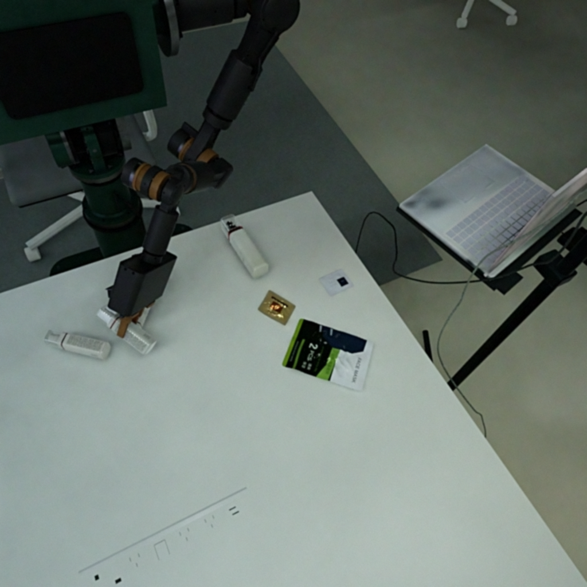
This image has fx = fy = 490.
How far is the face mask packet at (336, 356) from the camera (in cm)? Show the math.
Real size ≈ 16.4 cm
Opposite edges: (290, 341), (367, 366)
Apparent size = √((367 − 290)² + (366 − 341)²) = 81 px
Distance = focal length × real size / apparent size = 490 × 16.4 / 81 = 99.2 cm
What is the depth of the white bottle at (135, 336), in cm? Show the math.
Real size ≈ 5.8 cm
Opposite edges: (126, 329), (151, 348)
Apparent size = √((151 − 126)² + (348 − 329)²) = 31 px
Distance = focal length × real size / apparent size = 490 × 5.8 / 31 = 91.7 cm
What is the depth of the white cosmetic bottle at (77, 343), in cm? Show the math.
Real size ≈ 9.5 cm
Opposite edges: (59, 339), (109, 351)
Apparent size = √((109 − 59)² + (351 − 339)²) = 51 px
Distance = focal length × real size / apparent size = 490 × 9.5 / 51 = 91.3 cm
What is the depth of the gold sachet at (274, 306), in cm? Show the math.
Real size ≈ 6.9 cm
Opposite edges: (263, 299), (290, 316)
Apparent size = √((290 − 263)² + (316 − 299)²) = 32 px
Distance = focal length × real size / apparent size = 490 × 6.9 / 32 = 105.7 cm
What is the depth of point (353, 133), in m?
2.491
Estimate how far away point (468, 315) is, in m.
1.969
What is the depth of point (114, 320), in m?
0.915
